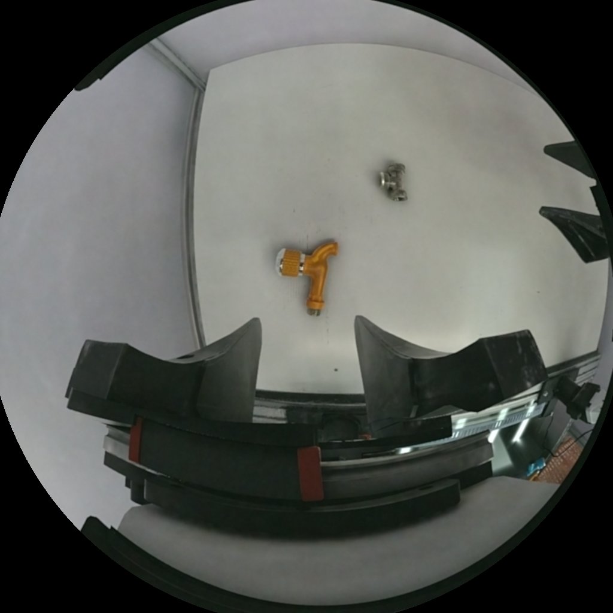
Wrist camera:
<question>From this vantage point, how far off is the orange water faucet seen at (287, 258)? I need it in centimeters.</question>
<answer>Approximately 29cm.</answer>
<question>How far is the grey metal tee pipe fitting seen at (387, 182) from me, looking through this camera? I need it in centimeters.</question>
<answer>I'd say 26cm.</answer>
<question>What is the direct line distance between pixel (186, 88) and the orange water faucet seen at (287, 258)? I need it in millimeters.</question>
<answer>About 510mm.</answer>
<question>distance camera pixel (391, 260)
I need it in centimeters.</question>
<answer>30cm or so.</answer>
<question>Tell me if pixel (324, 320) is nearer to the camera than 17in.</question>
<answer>Yes.</answer>
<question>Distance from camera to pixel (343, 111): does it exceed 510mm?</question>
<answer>No.</answer>
